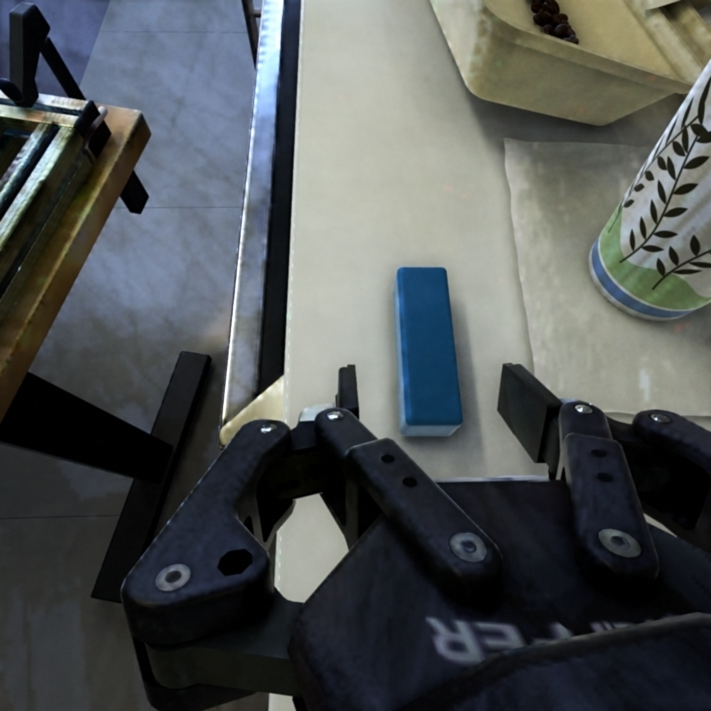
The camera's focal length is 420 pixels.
in-plane offset from the tool axis to point (633, 321): 11.6 centimetres to the right, then 1.1 centimetres up
measured fingertip distance to the blue block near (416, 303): 4.1 centimetres
point (633, 321) distance along gripper axis: 4.8 centimetres
depth at point (271, 153): 32.9 centimetres
point (271, 153) horizontal side vs hand: left
